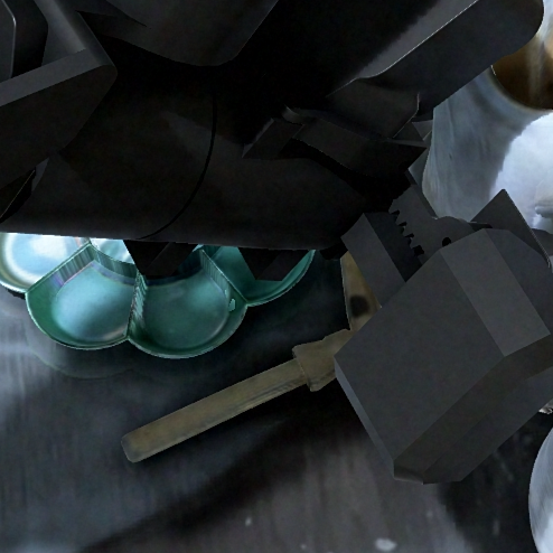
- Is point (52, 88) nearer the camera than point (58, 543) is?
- Yes
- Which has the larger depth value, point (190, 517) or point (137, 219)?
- Point (190, 517)
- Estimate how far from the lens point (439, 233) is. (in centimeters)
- 45.7 centimetres
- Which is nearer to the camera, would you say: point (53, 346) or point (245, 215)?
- Point (245, 215)
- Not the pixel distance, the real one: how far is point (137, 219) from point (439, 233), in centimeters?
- 8.4 centimetres
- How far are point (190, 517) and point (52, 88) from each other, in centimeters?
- 28.8 centimetres
